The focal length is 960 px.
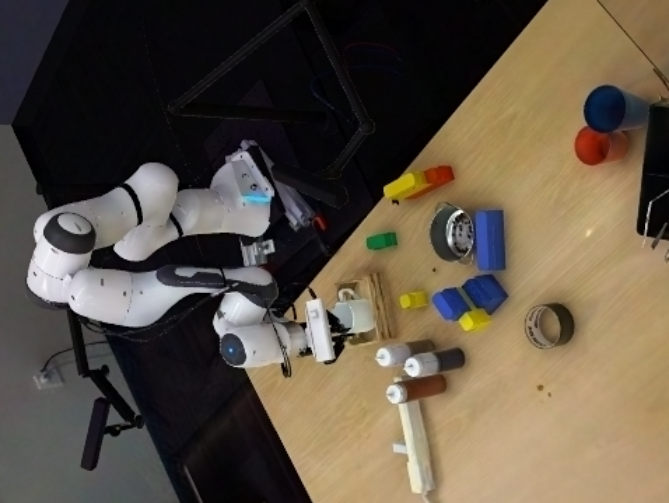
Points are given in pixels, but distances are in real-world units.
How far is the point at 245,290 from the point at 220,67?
45.5 centimetres

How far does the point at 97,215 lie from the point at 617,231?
1080mm

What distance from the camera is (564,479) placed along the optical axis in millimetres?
1930

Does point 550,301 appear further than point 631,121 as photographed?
Yes

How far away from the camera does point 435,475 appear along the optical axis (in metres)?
2.173

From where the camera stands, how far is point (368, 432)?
2319mm

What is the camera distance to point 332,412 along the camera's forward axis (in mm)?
2406

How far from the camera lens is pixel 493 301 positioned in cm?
198.4

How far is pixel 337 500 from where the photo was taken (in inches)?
94.71

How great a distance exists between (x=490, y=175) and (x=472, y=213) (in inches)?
3.50

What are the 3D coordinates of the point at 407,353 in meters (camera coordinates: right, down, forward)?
(0.160, 0.223, 2.084)

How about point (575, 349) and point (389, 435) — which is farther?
point (389, 435)

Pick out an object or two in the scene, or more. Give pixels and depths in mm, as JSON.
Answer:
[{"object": "sauce bottle", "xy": [424, 386], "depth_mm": 2084}, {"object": "green toy", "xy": [379, 241], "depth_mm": 2209}, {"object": "blue toy block", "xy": [451, 306], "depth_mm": 1931}, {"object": "blue cup", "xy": [629, 111], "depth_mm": 1669}]

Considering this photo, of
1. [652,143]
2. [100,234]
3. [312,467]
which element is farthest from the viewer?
[312,467]

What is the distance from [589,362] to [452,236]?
1.356ft

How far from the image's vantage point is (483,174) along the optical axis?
2038mm

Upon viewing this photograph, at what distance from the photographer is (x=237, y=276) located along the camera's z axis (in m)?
1.994

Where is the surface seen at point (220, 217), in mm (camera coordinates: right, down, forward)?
(-279, -82, 2334)
